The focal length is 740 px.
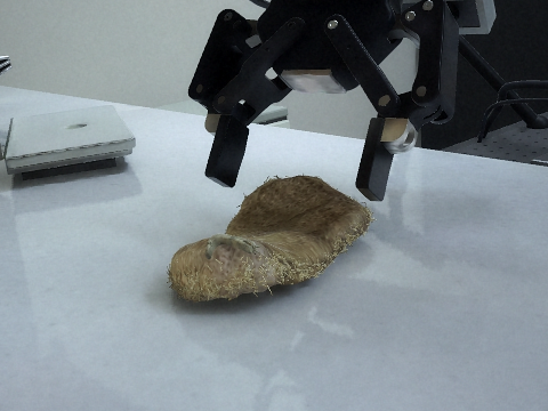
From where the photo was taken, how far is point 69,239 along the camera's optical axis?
0.44 metres

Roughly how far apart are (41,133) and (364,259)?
0.37 m

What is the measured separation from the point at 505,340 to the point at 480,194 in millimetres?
184

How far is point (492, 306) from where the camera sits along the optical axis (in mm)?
311

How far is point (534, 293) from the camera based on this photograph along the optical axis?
1.047 feet

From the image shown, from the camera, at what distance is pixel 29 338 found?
0.32 metres

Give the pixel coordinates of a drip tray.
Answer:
[69,147]

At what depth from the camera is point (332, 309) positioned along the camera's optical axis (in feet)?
1.05

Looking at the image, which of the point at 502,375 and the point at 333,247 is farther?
the point at 333,247

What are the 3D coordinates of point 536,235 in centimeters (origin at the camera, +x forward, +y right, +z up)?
(38.3, 13.5, -1.6)

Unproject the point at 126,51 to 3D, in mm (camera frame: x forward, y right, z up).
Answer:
(1891, -381, 395)

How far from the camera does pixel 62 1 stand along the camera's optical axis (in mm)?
1752

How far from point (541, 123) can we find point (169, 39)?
1.14 m

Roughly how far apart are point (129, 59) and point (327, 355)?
1.72 m

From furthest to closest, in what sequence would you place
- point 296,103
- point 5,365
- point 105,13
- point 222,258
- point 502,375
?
point 296,103 → point 105,13 → point 222,258 → point 5,365 → point 502,375

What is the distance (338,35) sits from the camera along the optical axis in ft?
1.25

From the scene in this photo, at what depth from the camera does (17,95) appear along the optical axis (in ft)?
3.45
